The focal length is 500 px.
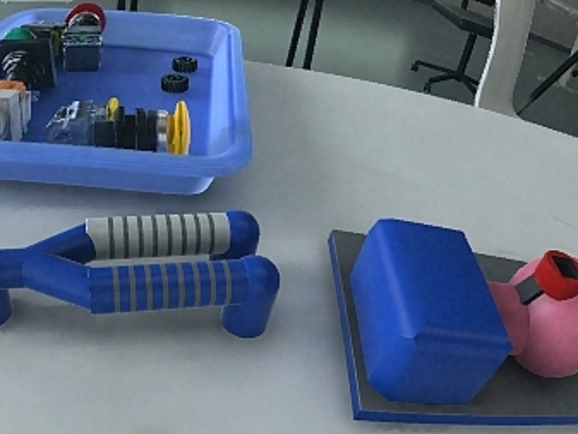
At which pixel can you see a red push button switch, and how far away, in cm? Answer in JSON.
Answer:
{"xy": [91, 23], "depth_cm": 39.8}

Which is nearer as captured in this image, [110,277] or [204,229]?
[110,277]

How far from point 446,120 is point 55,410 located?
1.383 ft

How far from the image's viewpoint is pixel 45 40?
12.56 inches

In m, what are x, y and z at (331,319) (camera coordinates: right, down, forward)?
(0.020, 0.047, 0.226)

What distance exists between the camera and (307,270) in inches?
9.83

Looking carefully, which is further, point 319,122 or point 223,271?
point 319,122

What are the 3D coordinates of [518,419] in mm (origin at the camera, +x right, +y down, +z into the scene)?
(104, 84, 193)

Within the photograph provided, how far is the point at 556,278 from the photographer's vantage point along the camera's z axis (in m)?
0.19

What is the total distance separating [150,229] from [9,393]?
0.09 m

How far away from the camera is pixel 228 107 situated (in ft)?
1.01

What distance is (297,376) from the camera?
0.20 meters

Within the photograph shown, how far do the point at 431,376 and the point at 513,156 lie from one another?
332mm

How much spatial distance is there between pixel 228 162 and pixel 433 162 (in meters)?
0.20

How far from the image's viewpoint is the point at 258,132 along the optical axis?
35.5 centimetres

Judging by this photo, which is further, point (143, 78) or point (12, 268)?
point (143, 78)

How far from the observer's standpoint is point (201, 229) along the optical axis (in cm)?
20.7

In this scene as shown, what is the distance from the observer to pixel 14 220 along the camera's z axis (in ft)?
0.76
